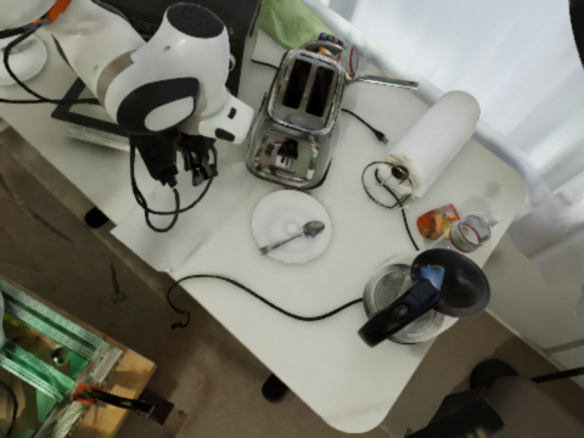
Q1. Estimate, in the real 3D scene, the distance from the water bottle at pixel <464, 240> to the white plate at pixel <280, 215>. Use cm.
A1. 37.2 centimeters.

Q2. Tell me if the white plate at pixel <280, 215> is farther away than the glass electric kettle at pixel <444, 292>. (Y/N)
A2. Y.

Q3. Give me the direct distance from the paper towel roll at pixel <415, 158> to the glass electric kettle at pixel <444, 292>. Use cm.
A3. 35.2 centimeters.

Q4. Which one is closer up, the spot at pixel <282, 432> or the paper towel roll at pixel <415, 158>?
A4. The paper towel roll at pixel <415, 158>.

